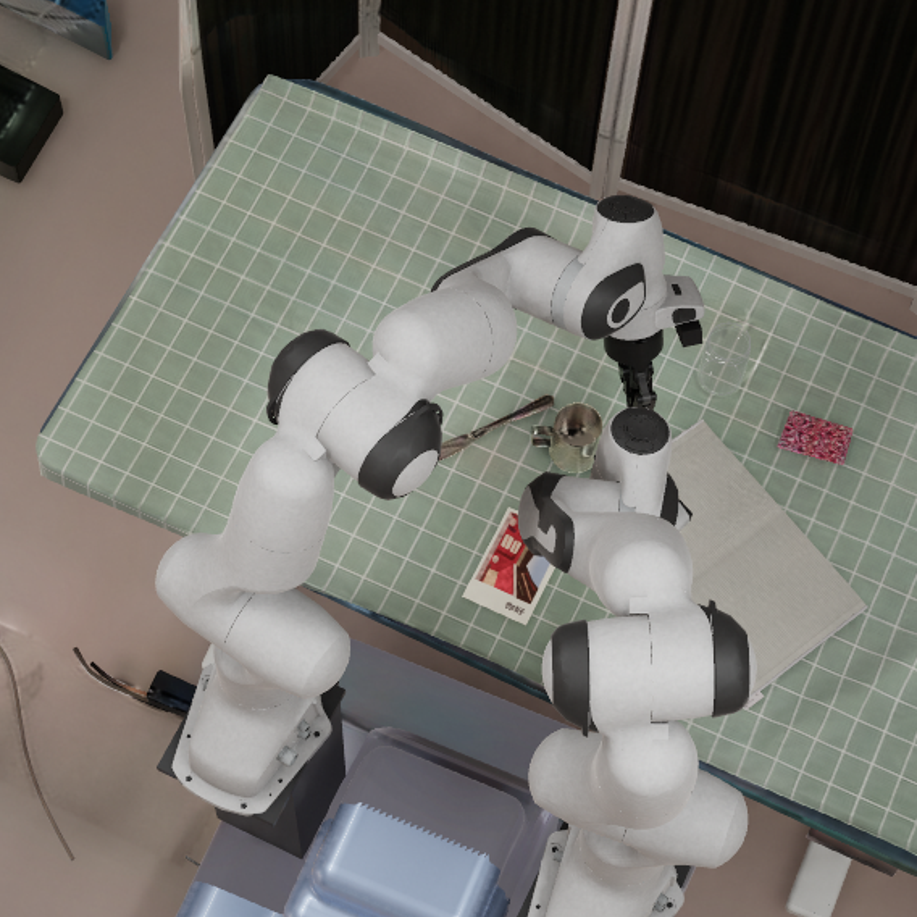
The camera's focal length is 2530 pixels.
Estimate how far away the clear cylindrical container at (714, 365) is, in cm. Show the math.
Actual size ≈ 6.1 cm
Edges: (702, 353), (747, 364)
Size in pixels = √((747 − 702)² + (364 − 353)²) = 46 px
Depth = focal length × actual size / size in pixels = 2530 × 6.1 / 46 = 335.5 cm
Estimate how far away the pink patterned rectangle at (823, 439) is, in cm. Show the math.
Actual size ≈ 9.0 cm
Edges: (784, 428), (849, 447)
Size in pixels = √((849 − 784)² + (447 − 428)²) = 68 px
Depth = focal length × actual size / size in pixels = 2530 × 9.0 / 68 = 334.9 cm
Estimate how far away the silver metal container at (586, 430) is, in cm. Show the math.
Actual size ≈ 8.6 cm
Edges: (557, 414), (589, 467)
Size in pixels = √((589 − 557)² + (467 − 414)²) = 62 px
Depth = focal length × actual size / size in pixels = 2530 × 8.6 / 62 = 350.9 cm
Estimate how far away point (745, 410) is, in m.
3.47
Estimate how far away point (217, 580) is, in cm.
290.7
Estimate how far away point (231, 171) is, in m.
3.62
